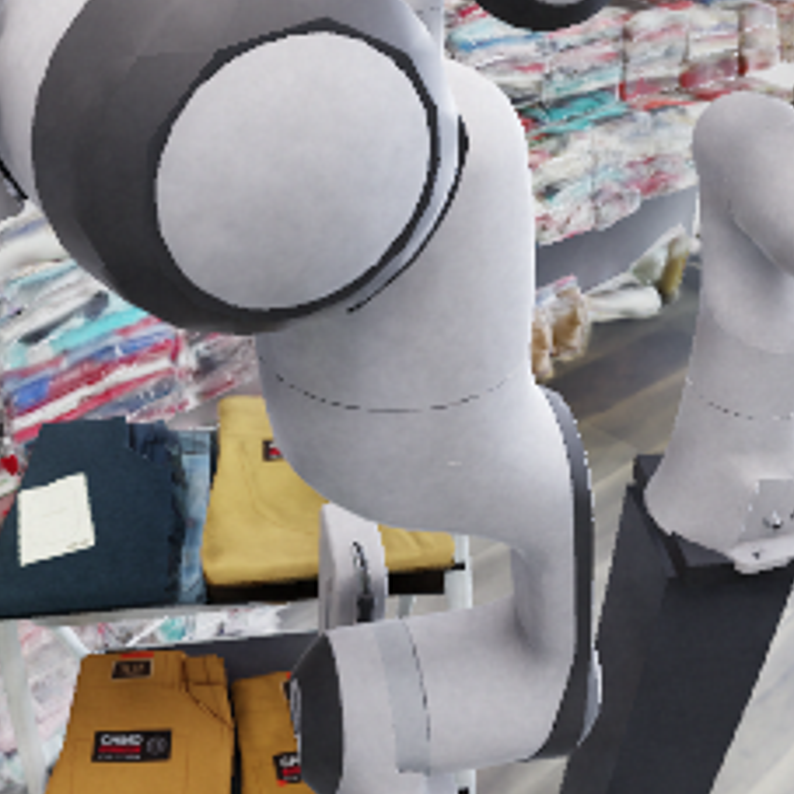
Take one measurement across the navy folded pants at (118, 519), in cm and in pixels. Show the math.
Physical size ≈ 17.0 cm
Edge pixels: (4, 519), (185, 519)
Apparent size = 185 - 4 = 181 px
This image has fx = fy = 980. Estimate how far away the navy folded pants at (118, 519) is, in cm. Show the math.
Distance = focal length · physical size / apparent size = 980 · 17.0 / 181 = 92.0 cm
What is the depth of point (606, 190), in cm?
201.1
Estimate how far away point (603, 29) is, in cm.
178.0
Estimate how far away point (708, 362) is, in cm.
78.5
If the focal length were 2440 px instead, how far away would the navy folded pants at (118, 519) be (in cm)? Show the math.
Distance = focal length · physical size / apparent size = 2440 · 17.0 / 181 = 229.2 cm
